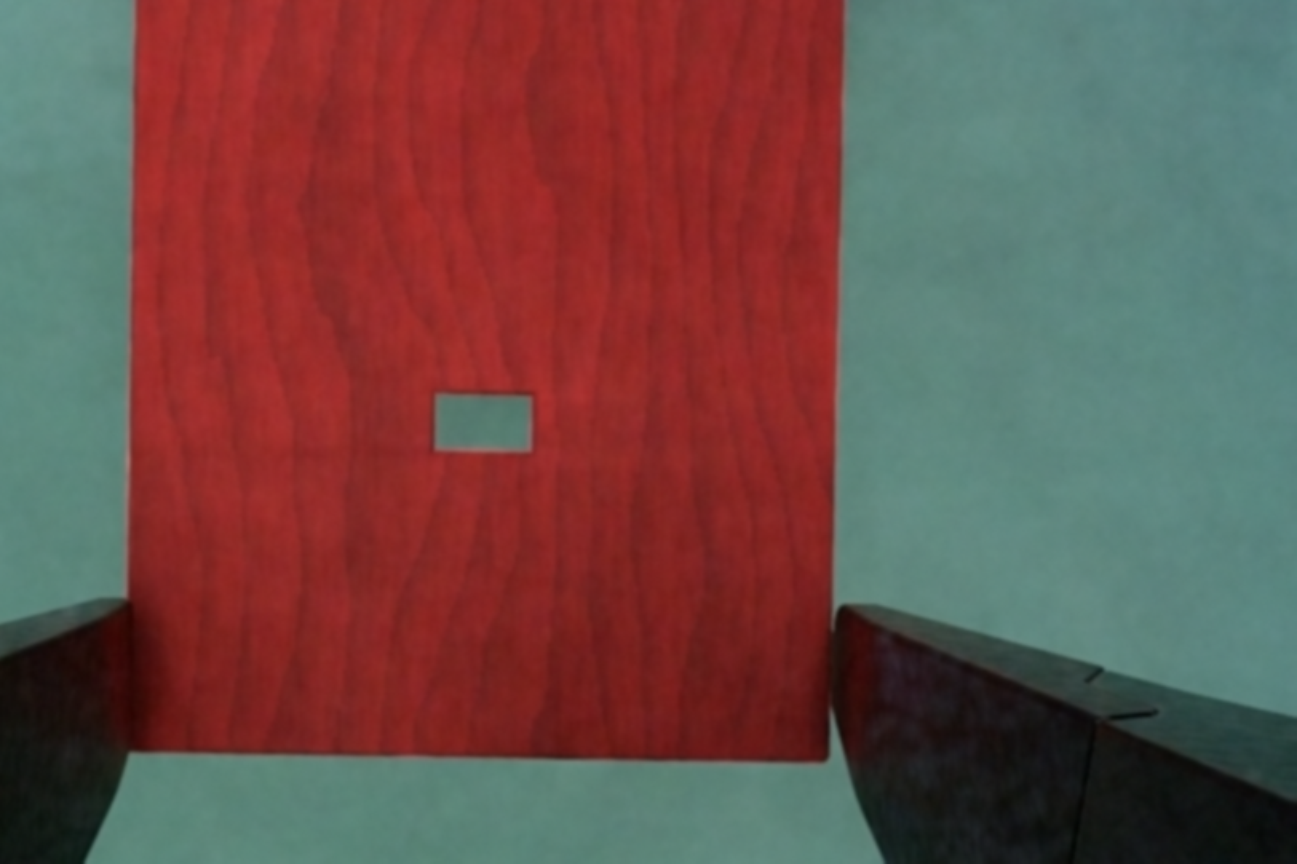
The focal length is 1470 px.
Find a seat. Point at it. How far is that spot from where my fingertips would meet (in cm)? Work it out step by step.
Where the fingertips would meet: pixel (479, 627), depth ≈ 14.9 cm
Seat: pixel (641, 251), depth ≈ 14.3 cm
Ahead = object depth − fingertip depth = 14.3 − 14.9 = -0.6 cm
Right of the fingertips ≈ 1.6 cm
Down from the fingertips ≈ -3.7 cm
Distance = √(ahead² + right² + down²) = √((-0.6)² + 1.6² + (-3.7)²) = 4.1 cm
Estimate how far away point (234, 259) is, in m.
0.14
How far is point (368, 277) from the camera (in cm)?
14.3
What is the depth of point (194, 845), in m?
0.26
